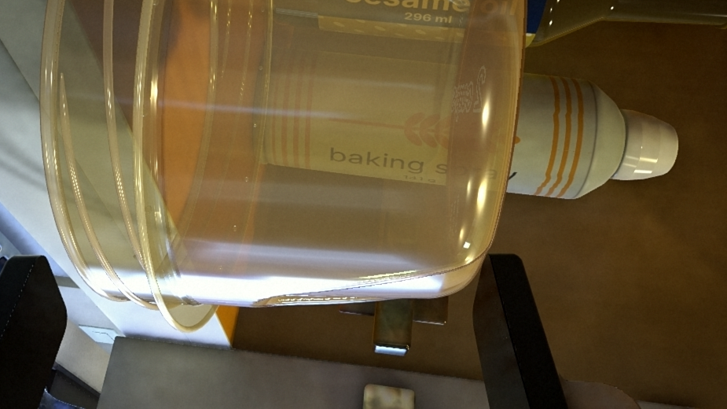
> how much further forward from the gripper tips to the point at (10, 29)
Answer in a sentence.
The forward offset of the point at (10, 29) from the gripper's fingertips along the approach axis is 7 millimetres.
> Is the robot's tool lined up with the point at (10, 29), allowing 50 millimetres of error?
Nope.
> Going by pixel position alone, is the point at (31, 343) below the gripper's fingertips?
Yep.
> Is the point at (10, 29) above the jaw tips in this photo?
Yep.
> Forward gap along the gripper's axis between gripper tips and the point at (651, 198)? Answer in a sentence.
Measured along the approach axis, the fingertips are short of the point at (651, 198) by 152 millimetres.
